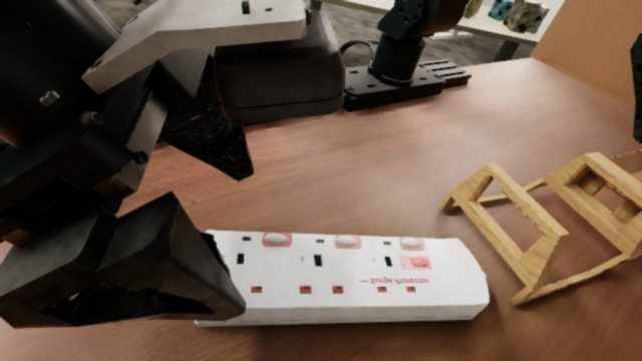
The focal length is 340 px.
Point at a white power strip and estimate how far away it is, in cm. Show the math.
Position in the image: (441, 292)
Opposite edges: (342, 234), (342, 322)
Apparent size = 322 − 234 = 88 px
True size ≈ 6.2 cm
Distance = focal length × true size / apparent size = 340 × 6.2 / 88 = 24.0 cm
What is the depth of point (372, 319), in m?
0.240
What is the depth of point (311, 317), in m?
0.226
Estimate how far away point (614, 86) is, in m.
0.725
